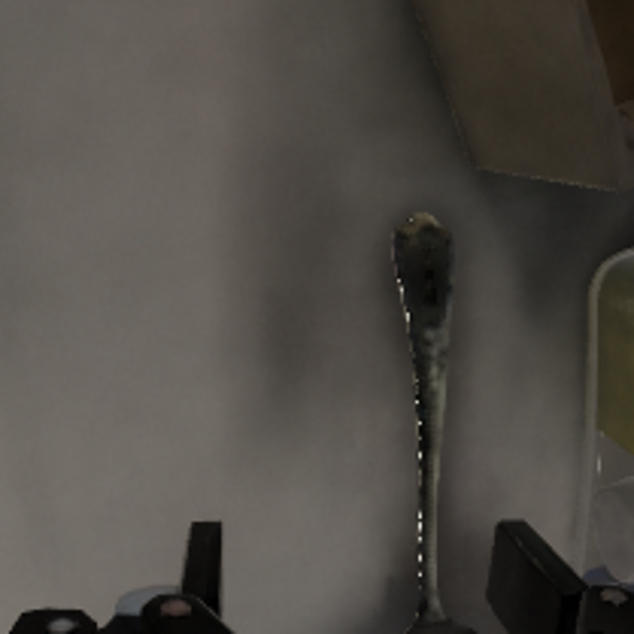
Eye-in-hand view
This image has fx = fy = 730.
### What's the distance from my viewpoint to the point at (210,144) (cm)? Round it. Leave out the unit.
18

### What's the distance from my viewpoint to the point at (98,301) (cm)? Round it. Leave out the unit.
18

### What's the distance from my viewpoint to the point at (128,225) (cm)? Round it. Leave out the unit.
18

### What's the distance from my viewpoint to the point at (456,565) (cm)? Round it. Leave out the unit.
25

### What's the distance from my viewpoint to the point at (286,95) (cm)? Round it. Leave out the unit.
19

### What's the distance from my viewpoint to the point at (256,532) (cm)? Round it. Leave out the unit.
22

